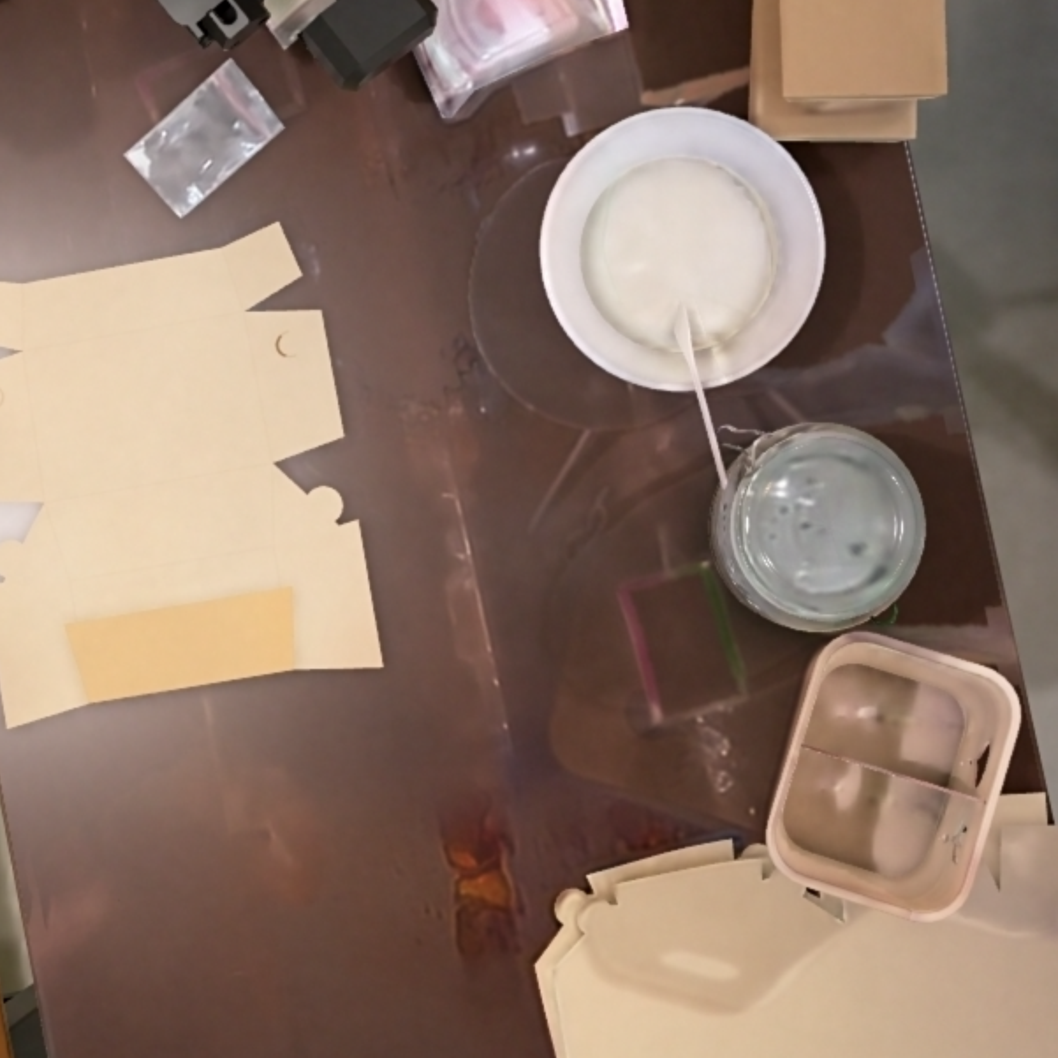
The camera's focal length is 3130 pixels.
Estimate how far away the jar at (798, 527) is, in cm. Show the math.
Actual span ≈ 11.3 cm
Edge pixels: (708, 527), (925, 527)
Apparent span = 925 − 708 = 217 px
Distance from the camera = focal length × actual span ÷ apparent span = 3130 × 11.3 ÷ 217 = 163.0 cm
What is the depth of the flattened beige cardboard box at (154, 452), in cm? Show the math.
Actual span ≈ 23.2 cm
Edge pixels: (123, 266), (193, 686)
Apparent span = √((193 − 123)² + (686 − 266)²) = 426 px
Distance from the camera = focal length × actual span ÷ apparent span = 3130 × 23.2 ÷ 426 = 170.5 cm
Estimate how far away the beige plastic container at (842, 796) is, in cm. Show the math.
Actual span ≈ 12.8 cm
Edge pixels: (855, 903), (931, 649)
Apparent span = √((931 − 855)² + (903 − 649)²) = 265 px
Distance from the camera = focal length × actual span ÷ apparent span = 3130 × 12.8 ÷ 265 = 151.2 cm
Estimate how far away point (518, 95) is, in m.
1.686
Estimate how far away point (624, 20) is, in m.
1.674
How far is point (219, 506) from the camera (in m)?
1.696
